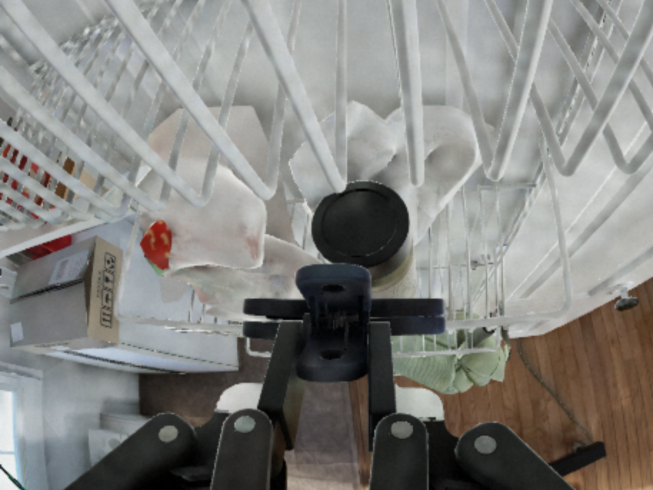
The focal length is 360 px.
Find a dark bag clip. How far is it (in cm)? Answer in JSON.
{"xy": [333, 340], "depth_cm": 12.0}
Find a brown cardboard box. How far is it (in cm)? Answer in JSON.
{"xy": [62, 320], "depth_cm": 69.4}
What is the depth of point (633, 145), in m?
0.232
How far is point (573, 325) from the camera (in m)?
1.338
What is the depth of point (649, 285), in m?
1.330
